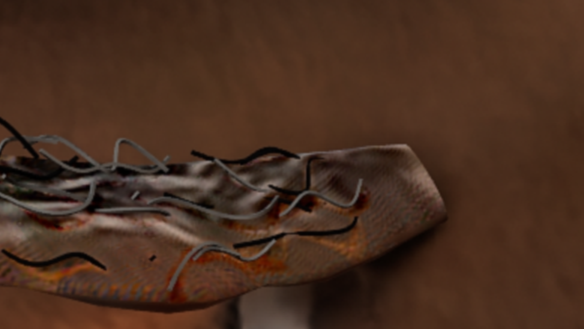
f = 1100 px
> Estimate how far from the lens the spot at pixel [173, 284] is. Answer in a sentence.
The camera is separated from the spot at pixel [173, 284] by 44.4 centimeters.
> Tell me how far into the scene the spot at pixel [8, 284] sits, measured from the camera. Answer in a sentence.
The camera sees the spot at pixel [8, 284] at a depth of 41.2 centimeters.
> please estimate depth for the spot at pixel [125, 245]
Answer in a sentence.
In this image, the depth of the spot at pixel [125, 245] is roughly 44.2 centimeters.
> What is the true 3D distance from the spot at pixel [278, 185] to the spot at pixel [282, 179]? Answer in a sentence.
A string stretched from the spot at pixel [278, 185] to the spot at pixel [282, 179] would measure 0.4 centimeters.
> From the camera, how far is the spot at pixel [282, 179]? Answer in a sentence.
The spot at pixel [282, 179] has a depth from the camera of 51.2 centimeters.
> How far is the spot at pixel [222, 179] from where the picture was taken? Answer in a sentence.
Seen from the camera, the spot at pixel [222, 179] lies at a depth of 50.1 centimeters.
> What's the range from the camera to the spot at pixel [225, 205]? Answer in a sentence.
As far as I can tell, the spot at pixel [225, 205] is 49.2 centimeters from the camera.
